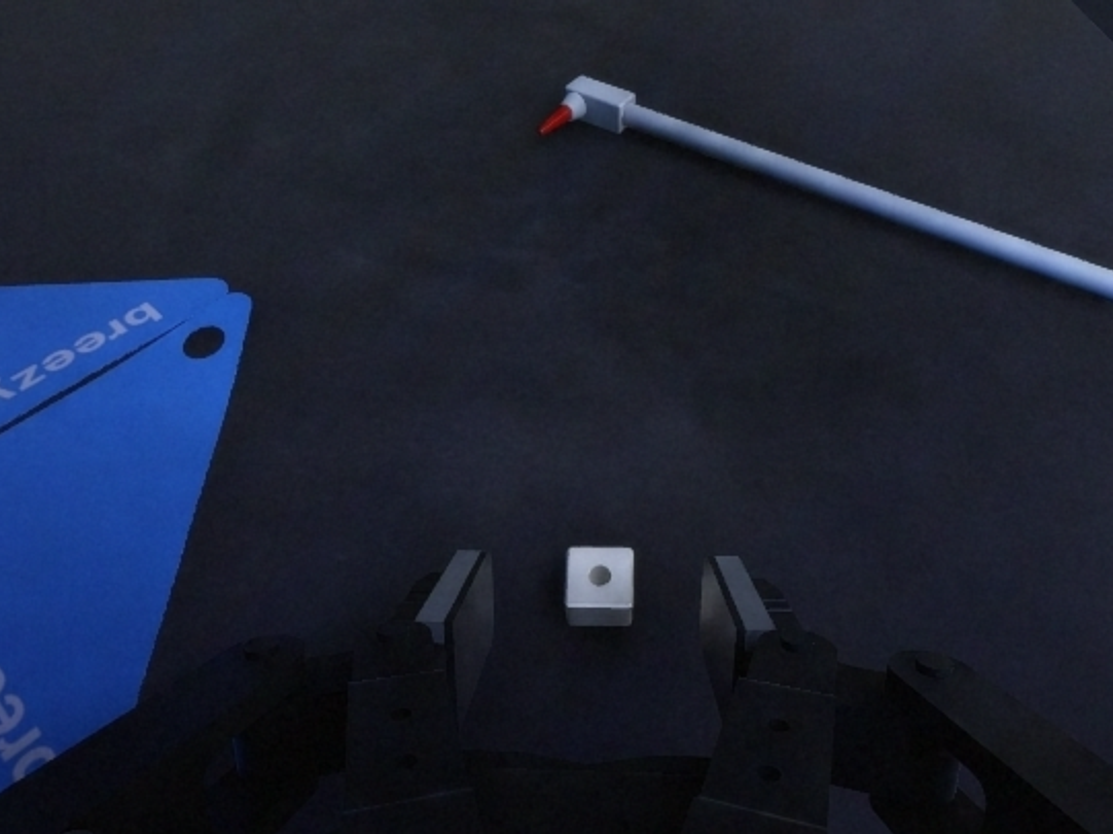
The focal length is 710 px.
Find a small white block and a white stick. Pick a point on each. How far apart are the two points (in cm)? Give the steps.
Small white block: at (581, 598), depth ≈ 17.1 cm
White stick: at (1097, 283), depth ≈ 23.9 cm
Gap in the image plane ≈ 19.9 cm
Depth gap = 23.9 - 17.1 = 6.8 cm
Straight-line distance = √(gap in the image plane² + depth gap²) = √(19.9² + 6.8²) = 21.0 cm
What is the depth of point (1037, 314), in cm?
24.1
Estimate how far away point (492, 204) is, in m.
0.279
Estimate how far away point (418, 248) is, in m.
0.265
